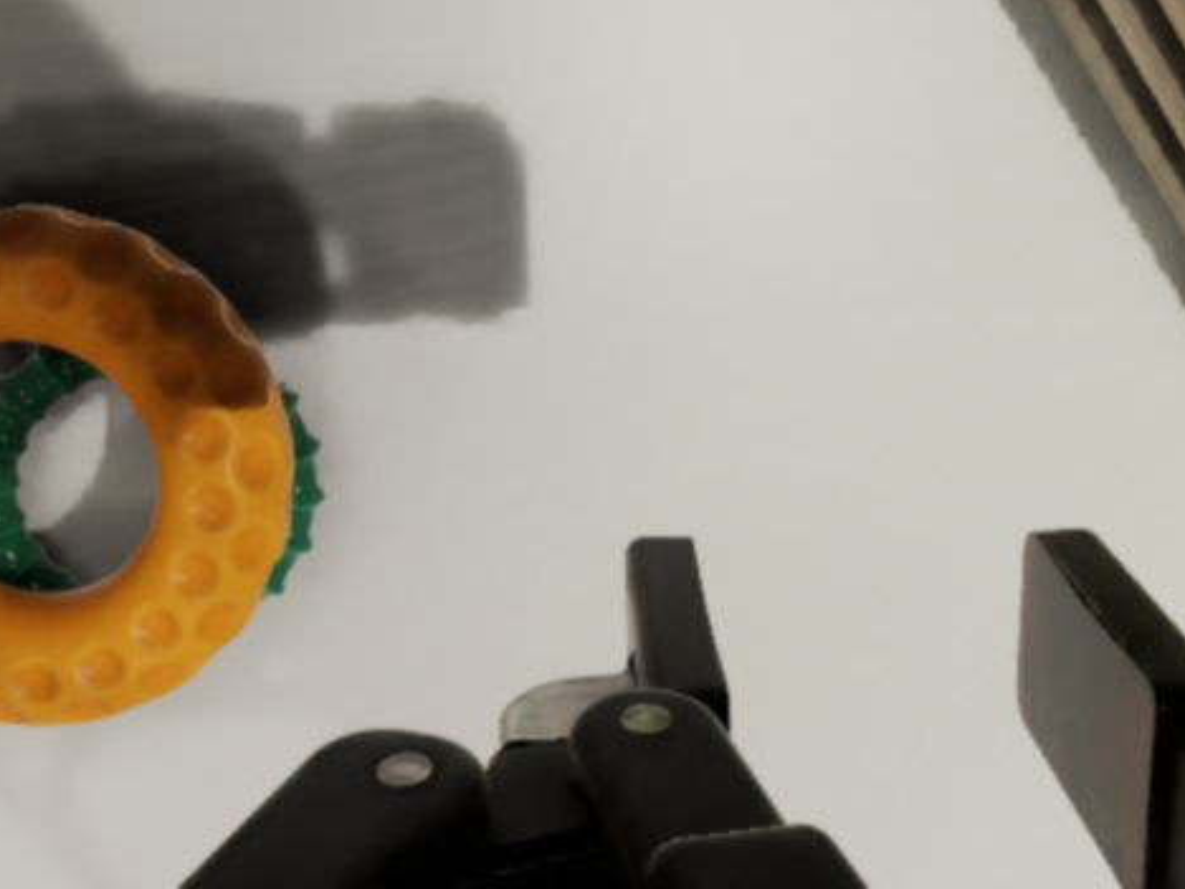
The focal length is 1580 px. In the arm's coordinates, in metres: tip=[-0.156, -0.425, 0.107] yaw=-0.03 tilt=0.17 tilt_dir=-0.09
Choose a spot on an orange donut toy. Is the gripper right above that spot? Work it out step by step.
Orange donut toy: pixel (56, 662)
Going straight down, the gripper lands at: (596, 285)
Gap right in the picture ≈ -0.099 m
Gap up in the picture ≈ -0.047 m
Picture right, in the arm's axes = (cos(yaw), sin(yaw)) = (cos(-0.03), sin(-0.03)) = (1.000, -0.030)
Picture up, in the arm's axes = (-sin(yaw), cos(yaw)) = (0.030, 1.000)
Move = gap right · picture right + gap up · picture up = -0.099 · (1.000, -0.030) + (-0.047) · (0.030, 1.000) = (-0.100, -0.044) m
New position = tip + move = (-0.156, -0.425) + (-0.100, -0.044) = (-0.256, -0.469) m
Distance to move = √((-0.100)² + (-0.044)²) = 0.109 m
Lined up (within 0.02 m)? 0.109 ≥ 0.02, so no
